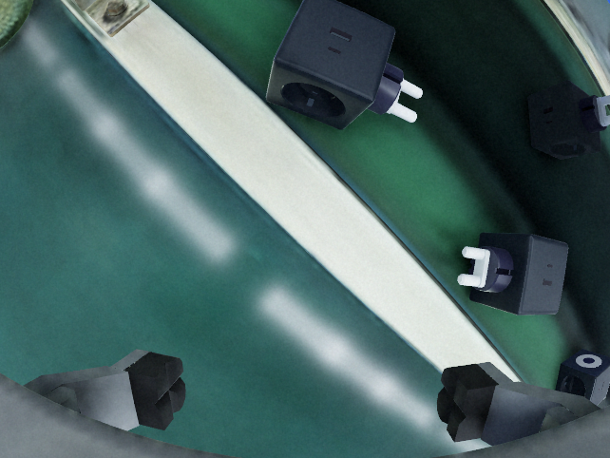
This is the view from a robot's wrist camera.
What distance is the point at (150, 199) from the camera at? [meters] Somewhere near 0.185 m.
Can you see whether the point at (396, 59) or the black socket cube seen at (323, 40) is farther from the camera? I think the point at (396, 59).
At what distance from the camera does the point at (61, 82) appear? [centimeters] Depth: 16.7 cm.
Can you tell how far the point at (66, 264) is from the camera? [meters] Roughly 0.173 m from the viewpoint.
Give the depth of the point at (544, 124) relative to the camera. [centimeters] 22.1 cm.
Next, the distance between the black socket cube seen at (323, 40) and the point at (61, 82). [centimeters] Estimated: 19.5 cm.
